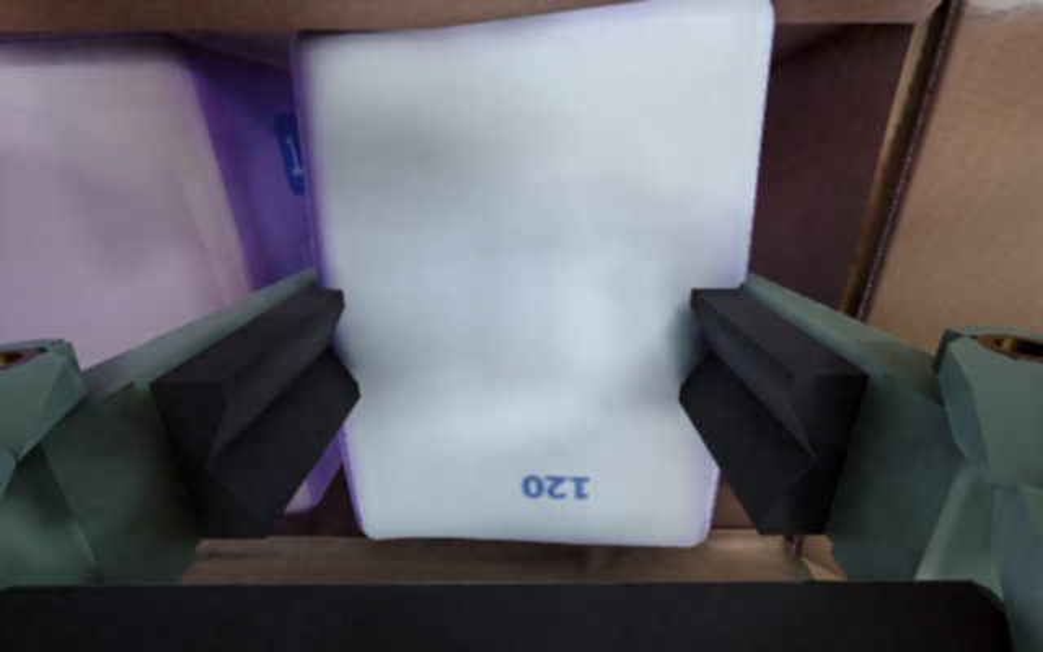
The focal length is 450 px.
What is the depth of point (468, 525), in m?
0.097
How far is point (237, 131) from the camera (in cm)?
8.2
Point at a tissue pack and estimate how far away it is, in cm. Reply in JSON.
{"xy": [522, 183], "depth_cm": 7.2}
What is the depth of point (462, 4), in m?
0.062
